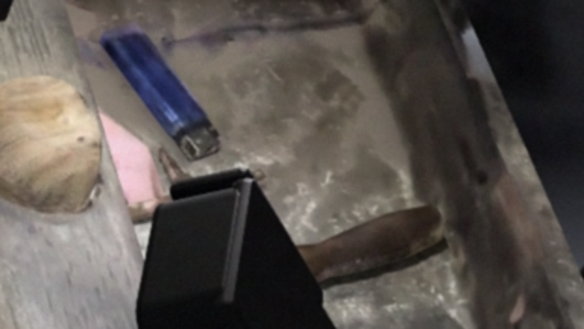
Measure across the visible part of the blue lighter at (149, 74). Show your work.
Physical span ≈ 8.9 cm
Edges: (114, 27), (210, 155)
Span in the image = √((210 - 114)² + (155 - 27)²) = 160 px
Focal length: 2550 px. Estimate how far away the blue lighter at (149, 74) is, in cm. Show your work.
Distance = focal length × physical span / span in the image = 2550 × 8.9 / 160 = 141.8 cm
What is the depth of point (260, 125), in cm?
136.8
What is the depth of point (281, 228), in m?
0.608
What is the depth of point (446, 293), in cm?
132.7
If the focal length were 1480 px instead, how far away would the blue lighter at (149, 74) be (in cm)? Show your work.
Distance = focal length × physical span / span in the image = 1480 × 8.9 / 160 = 82.3 cm
